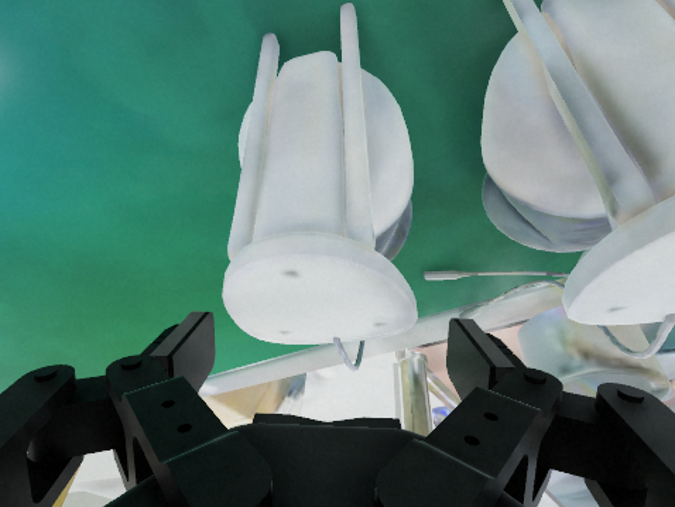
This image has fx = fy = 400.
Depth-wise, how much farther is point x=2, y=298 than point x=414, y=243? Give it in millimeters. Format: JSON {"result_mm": 93}
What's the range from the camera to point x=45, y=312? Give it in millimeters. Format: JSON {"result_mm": 435}
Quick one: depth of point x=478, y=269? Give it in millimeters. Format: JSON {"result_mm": 344}
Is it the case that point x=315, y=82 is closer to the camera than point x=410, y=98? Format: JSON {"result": true}
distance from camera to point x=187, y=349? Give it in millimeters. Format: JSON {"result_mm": 118}
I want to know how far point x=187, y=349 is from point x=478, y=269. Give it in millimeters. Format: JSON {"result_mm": 279}
